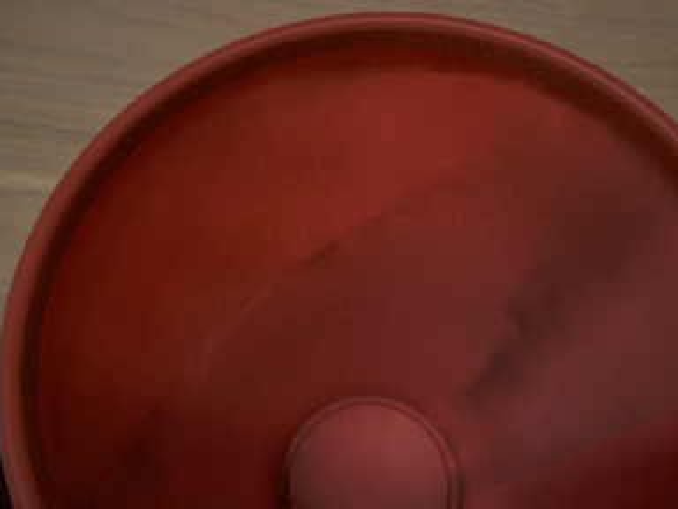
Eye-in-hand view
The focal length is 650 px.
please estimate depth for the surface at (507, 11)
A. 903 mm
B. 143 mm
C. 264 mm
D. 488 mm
C

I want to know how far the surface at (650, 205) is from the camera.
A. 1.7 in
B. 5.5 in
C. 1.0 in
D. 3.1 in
D

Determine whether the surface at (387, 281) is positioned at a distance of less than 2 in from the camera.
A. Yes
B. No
B

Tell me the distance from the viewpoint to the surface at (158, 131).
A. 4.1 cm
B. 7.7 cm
B

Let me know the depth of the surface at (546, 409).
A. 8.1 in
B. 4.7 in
B

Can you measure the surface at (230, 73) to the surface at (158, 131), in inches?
0.4 in

